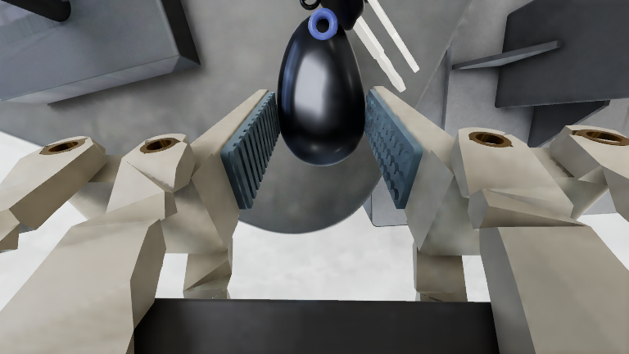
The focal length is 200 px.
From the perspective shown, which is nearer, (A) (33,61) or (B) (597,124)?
(A) (33,61)

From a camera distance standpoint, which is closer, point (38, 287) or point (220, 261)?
point (38, 287)

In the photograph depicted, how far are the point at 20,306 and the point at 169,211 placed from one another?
13 mm

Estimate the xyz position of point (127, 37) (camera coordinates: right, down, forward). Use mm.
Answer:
(-114, -85, 124)

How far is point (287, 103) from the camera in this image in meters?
0.090

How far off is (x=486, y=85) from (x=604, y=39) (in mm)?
111

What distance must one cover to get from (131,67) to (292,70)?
0.385ft

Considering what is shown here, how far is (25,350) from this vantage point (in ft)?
0.046

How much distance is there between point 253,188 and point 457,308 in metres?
0.053

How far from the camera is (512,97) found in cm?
26.9

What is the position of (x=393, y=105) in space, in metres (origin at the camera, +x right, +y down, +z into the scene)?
(0.026, -0.024, 0.067)

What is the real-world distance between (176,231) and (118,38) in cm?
15.4

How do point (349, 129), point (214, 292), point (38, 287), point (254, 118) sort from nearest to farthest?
point (38, 287), point (214, 292), point (254, 118), point (349, 129)

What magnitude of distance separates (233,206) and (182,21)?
0.153m

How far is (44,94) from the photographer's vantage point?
14.1cm

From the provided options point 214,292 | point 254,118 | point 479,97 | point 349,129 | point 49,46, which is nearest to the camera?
point 214,292

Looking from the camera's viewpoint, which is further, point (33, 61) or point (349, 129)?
point (33, 61)

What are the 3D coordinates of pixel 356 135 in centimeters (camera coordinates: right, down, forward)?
(1.9, -1.9, 9.1)

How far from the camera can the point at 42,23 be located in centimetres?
12.3

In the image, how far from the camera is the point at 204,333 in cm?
1.8

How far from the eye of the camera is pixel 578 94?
20.1 centimetres

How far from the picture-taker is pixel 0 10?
0.401 ft

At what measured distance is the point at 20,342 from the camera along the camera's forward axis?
0.046 feet

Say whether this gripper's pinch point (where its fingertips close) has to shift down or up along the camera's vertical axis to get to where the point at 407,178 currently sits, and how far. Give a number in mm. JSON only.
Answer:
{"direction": "down", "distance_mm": 31}

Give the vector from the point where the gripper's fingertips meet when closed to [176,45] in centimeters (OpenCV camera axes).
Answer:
(-8.7, -5.0, 3.0)

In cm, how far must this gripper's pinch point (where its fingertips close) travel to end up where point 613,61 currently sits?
27.6

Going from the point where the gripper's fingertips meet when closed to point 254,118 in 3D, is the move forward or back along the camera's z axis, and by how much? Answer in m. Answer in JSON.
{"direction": "back", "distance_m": 0.031}
